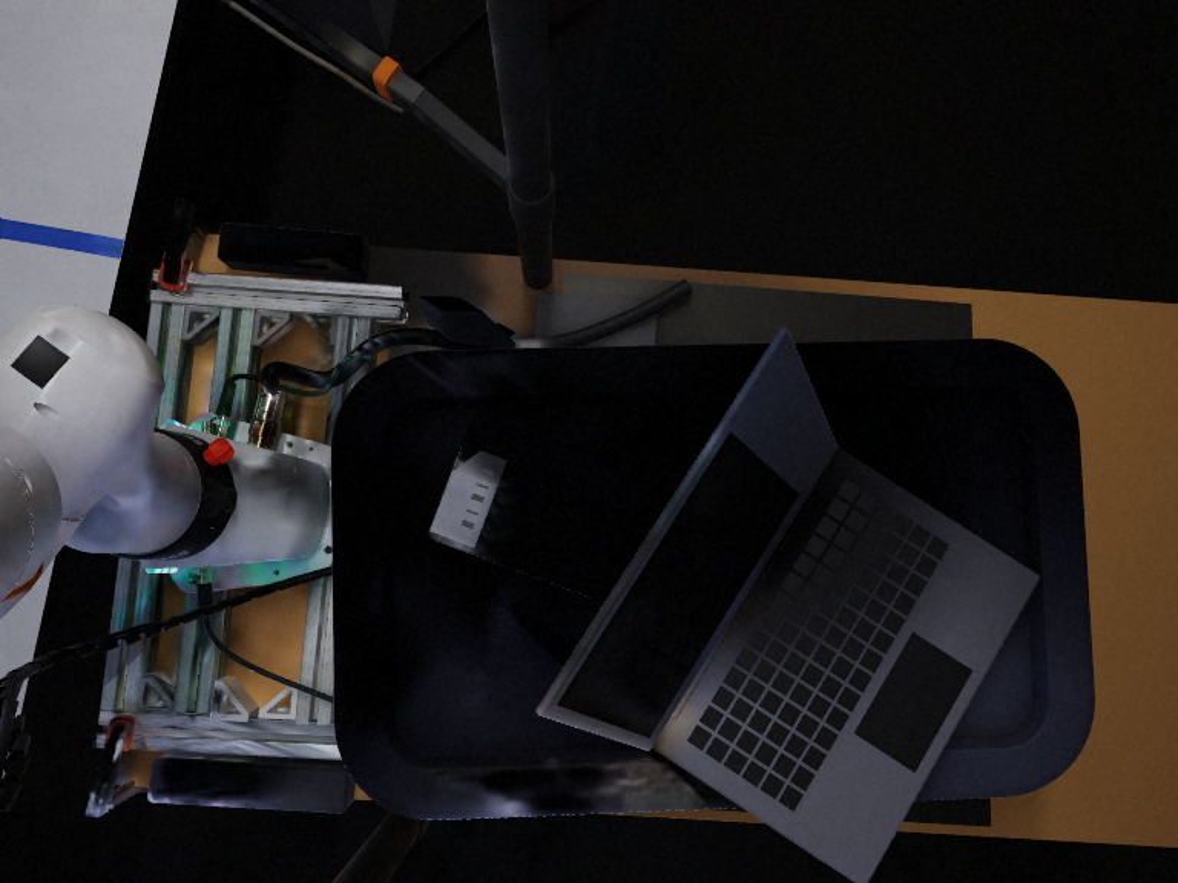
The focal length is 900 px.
(1) What's the distance between the laptop at x=821, y=598 and the small black box at x=583, y=503, in cm? Reply in plain English.
Solution: Estimated: 22.3 centimeters.
(2) Width across the small black box at x=583, y=503, please. (Unit: cm) Reply in plain English.
Solution: Around 15.4 centimeters, I'd say.
